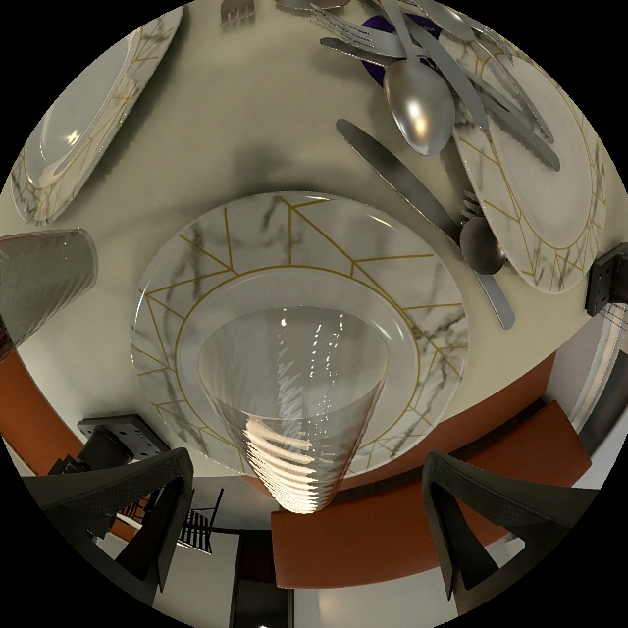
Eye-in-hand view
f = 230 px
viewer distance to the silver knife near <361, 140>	10 centimetres
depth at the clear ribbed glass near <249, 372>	13 centimetres
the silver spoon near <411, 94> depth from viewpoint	6 centimetres
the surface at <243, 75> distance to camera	8 centimetres
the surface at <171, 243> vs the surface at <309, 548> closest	The surface at <171, 243>
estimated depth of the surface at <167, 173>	11 centimetres
